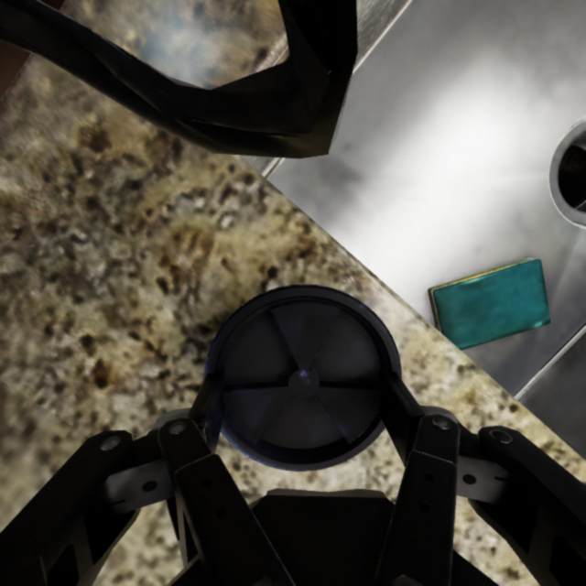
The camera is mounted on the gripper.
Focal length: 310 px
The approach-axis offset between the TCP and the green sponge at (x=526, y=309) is 17.7 centimeters.
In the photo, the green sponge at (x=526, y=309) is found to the right of the gripper.
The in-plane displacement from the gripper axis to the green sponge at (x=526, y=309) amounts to 24.5 centimeters right and 1.8 centimeters down.
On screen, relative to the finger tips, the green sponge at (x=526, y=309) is higher.
